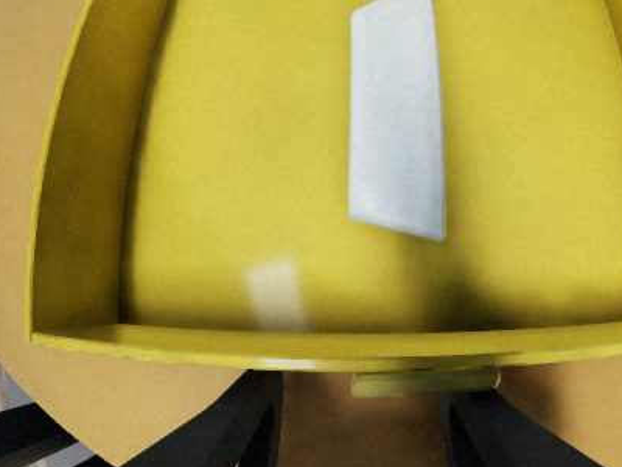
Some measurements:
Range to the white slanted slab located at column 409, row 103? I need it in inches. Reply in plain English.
The distance between the camera and the white slanted slab located at column 409, row 103 comes out to 4.7 inches.
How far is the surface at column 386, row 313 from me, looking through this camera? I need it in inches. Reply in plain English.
Relative to the camera, the surface at column 386, row 313 sits at a depth of 4.6 inches.
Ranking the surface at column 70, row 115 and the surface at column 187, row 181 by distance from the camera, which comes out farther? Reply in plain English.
Of the two, the surface at column 70, row 115 and the surface at column 187, row 181, the farther is the surface at column 187, row 181.
